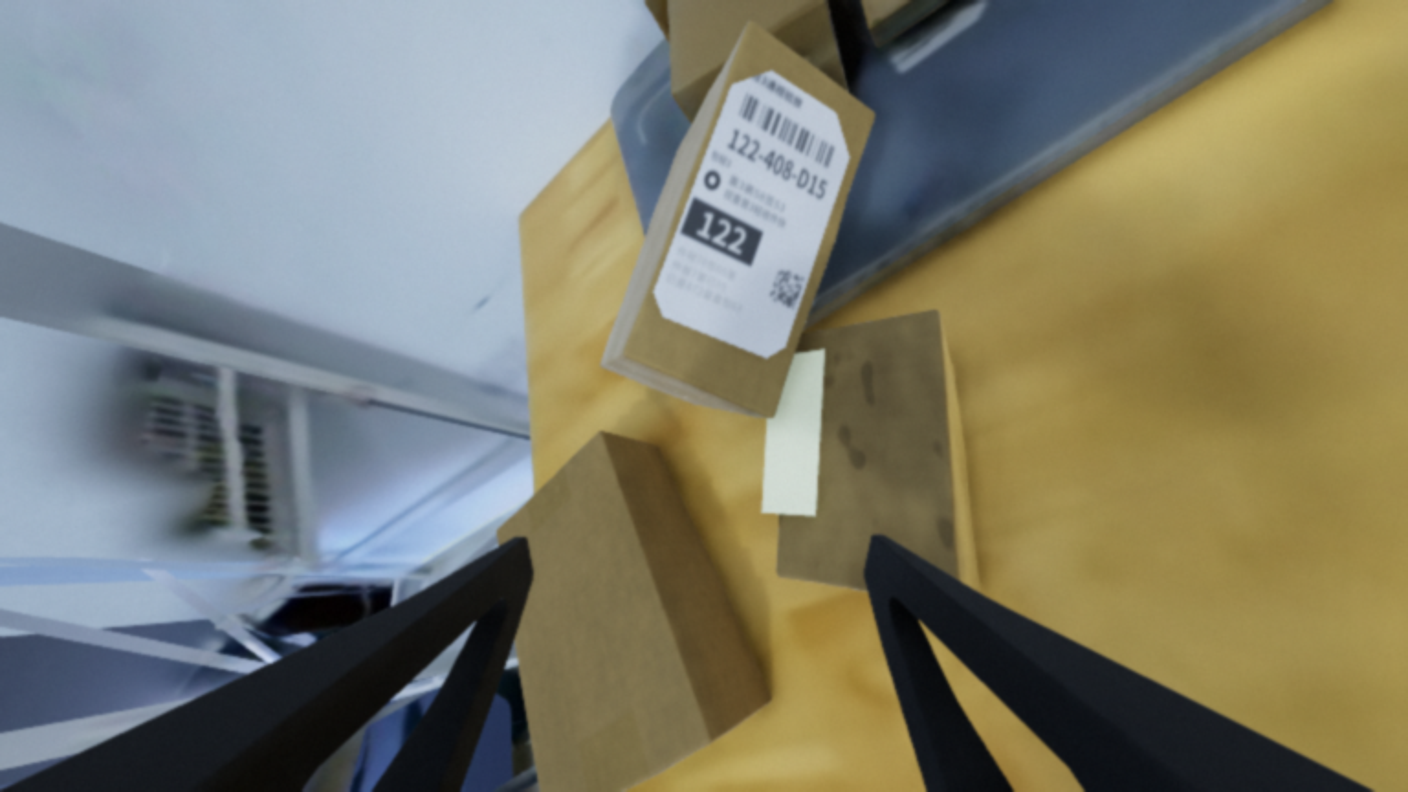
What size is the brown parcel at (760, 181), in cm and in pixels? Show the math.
Actual size ≈ 17.1 cm
Endpoints: (683, 399), (804, 60)
Apparent size = √((804 − 683)² + (399 − 60)²) = 360 px
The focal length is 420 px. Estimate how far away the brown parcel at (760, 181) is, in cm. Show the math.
Distance from the camera = focal length × actual size / apparent size = 420 × 17.1 / 360 = 20.0 cm
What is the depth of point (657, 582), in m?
0.235
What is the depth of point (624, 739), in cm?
21.6
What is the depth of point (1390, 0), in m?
0.179
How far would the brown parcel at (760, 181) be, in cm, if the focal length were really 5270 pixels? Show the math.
Distance from the camera = focal length × actual size / apparent size = 5270 × 17.1 / 360 = 250.3 cm
